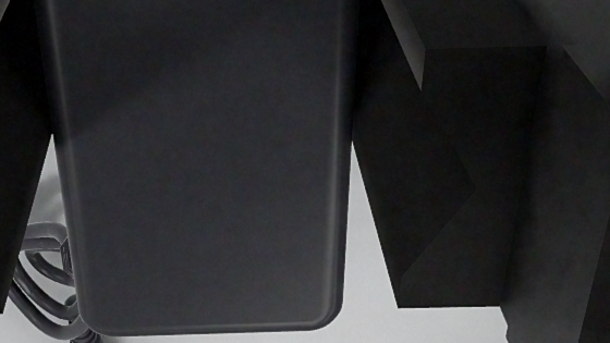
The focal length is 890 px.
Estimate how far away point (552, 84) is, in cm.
5.5
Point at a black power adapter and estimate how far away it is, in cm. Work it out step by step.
Location: (182, 57)
Edges: (39, 38), (358, 28)
Size in pixels = sqrt((358 - 39)^2 + (38 - 28)^2) = 319 px
Actual size: about 2.8 cm
Depth = focal length * actual size / size in pixels = 890 * 2.8 / 319 = 7.8 cm
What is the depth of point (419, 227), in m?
0.065
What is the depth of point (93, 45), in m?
0.080
